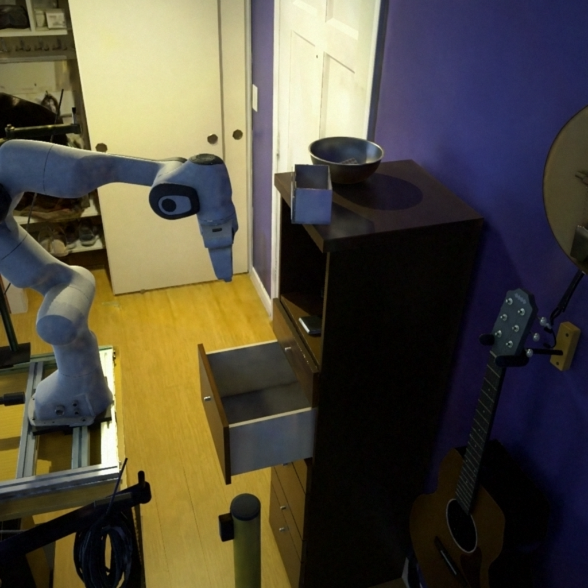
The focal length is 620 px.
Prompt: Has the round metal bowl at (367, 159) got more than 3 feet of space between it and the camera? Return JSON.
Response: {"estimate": true}

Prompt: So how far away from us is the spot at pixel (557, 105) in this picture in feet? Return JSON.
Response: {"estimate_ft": 4}

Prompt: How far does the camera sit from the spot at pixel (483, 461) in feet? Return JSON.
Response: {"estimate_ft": 4}

